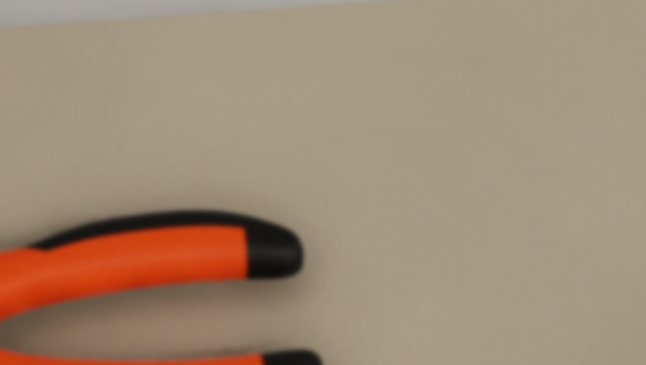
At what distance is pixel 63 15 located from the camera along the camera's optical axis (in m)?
0.46

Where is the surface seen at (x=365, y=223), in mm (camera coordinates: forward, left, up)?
(403, -12, -11)

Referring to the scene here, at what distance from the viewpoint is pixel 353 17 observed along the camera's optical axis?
46.0 centimetres

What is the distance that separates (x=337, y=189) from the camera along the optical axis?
1.346 ft

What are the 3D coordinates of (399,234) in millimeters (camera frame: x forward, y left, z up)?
(400, -20, -14)

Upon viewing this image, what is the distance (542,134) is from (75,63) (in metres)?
0.14

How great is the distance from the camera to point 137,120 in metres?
0.42

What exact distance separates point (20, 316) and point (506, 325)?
12.2 centimetres

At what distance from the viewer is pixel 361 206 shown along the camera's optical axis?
407mm

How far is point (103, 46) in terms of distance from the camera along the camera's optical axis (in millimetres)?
444

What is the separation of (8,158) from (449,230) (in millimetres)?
121

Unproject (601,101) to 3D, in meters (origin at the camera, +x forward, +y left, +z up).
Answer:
(0.441, -0.082, 0.024)

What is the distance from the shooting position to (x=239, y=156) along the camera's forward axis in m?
0.42

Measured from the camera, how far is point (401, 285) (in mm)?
389

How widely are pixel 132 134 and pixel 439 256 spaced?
0.305ft

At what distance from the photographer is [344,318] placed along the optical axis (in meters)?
0.38
